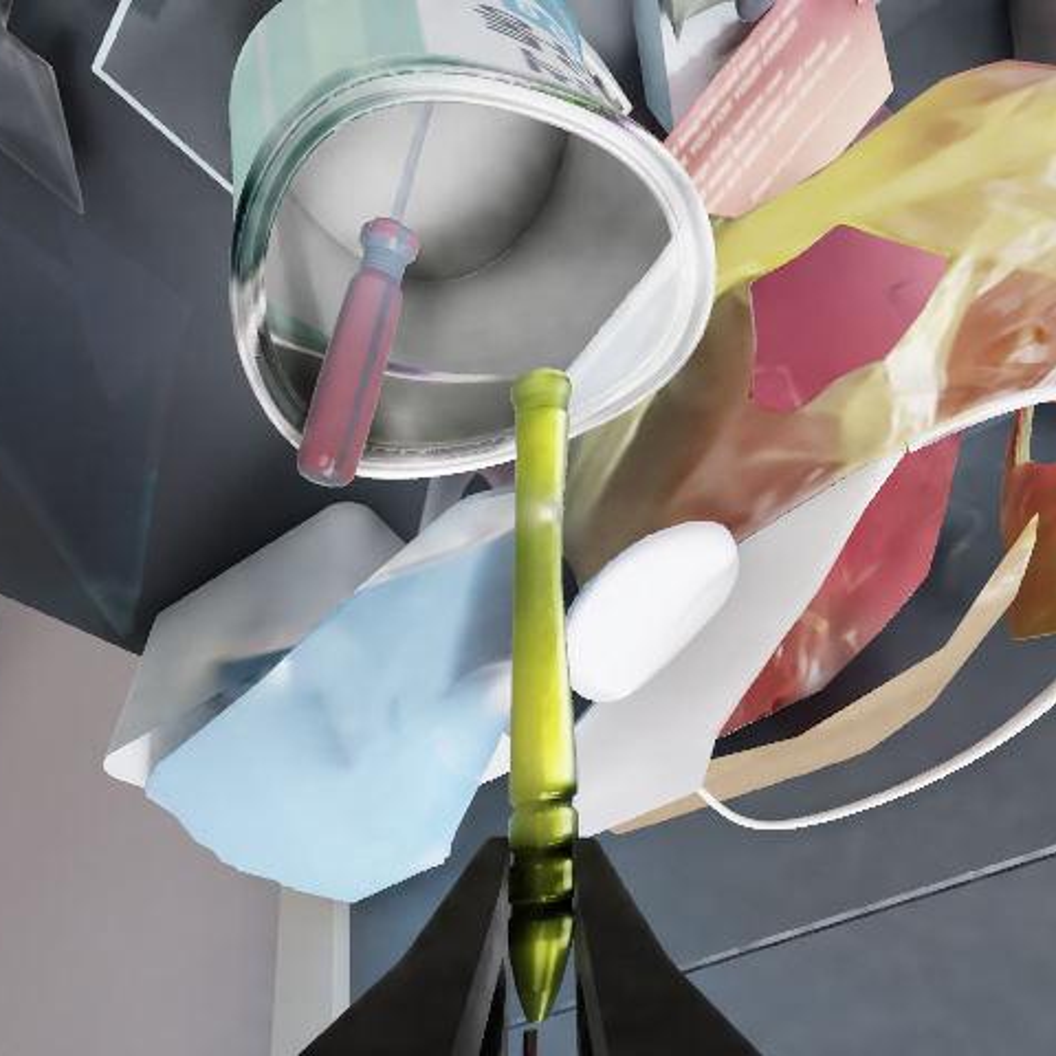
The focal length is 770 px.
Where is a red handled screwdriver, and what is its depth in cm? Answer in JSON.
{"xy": [350, 364], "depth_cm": 16.9}
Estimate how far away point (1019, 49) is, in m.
0.270
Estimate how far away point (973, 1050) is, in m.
0.297
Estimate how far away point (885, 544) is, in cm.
34.1
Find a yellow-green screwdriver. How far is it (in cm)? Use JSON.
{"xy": [537, 408], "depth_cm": 13.2}
